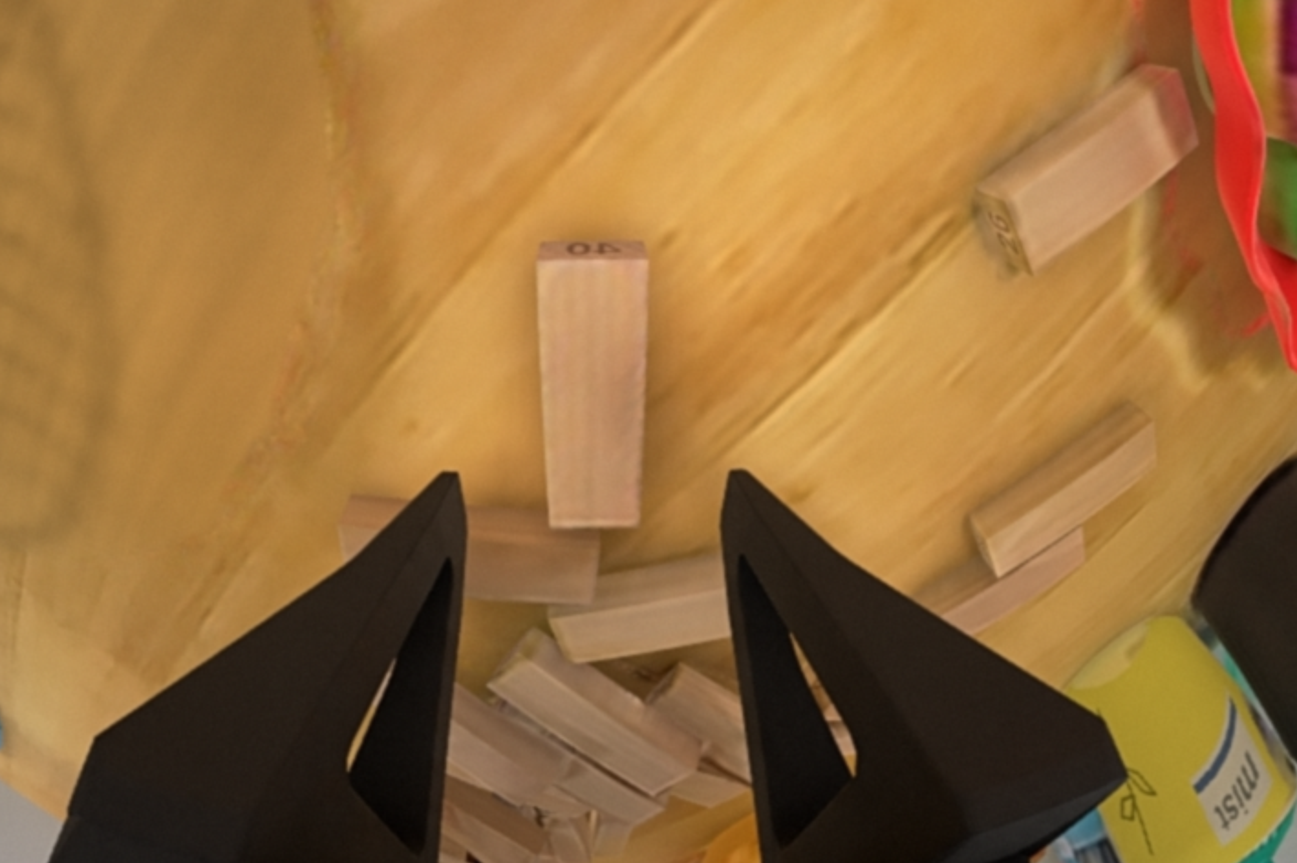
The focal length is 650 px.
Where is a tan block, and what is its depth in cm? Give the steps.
Location: (586, 315)
Edges: (541, 384), (645, 384)
Size in pixels = 645 - 541 = 104 px
True size ≈ 2.1 cm
Depth = focal length * true size / size in pixels = 650 * 2.1 / 104 = 13.1 cm
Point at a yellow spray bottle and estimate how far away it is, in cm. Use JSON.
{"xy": [1169, 799], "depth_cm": 14.4}
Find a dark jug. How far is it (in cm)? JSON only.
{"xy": [1292, 567], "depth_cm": 14.8}
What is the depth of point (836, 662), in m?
0.06
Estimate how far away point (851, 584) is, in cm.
6.9
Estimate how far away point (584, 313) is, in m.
0.13
